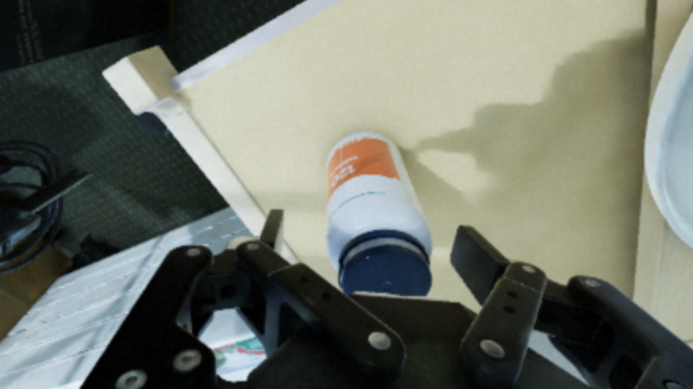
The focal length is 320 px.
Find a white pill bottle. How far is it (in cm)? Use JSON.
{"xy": [377, 210], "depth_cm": 13.8}
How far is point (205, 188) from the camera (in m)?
1.05
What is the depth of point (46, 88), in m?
0.88
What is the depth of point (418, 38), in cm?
17.5
